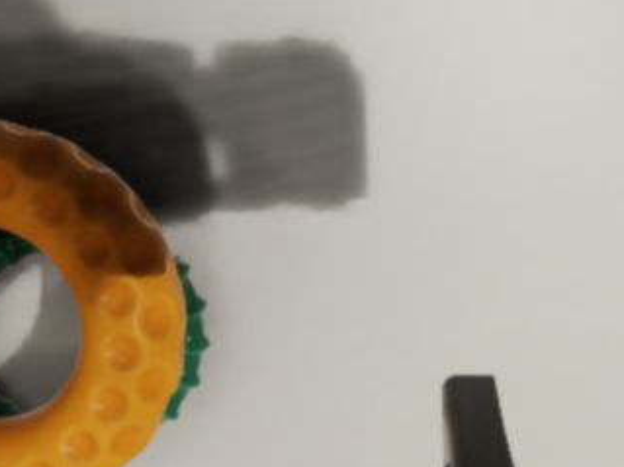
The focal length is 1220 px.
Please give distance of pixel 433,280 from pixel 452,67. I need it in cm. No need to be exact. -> 5 cm
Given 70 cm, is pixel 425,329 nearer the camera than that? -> yes
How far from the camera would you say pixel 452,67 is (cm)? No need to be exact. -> 29 cm
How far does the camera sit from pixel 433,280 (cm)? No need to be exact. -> 30 cm
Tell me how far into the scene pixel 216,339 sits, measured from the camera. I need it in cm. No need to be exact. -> 30 cm
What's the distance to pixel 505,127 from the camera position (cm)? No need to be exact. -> 29 cm
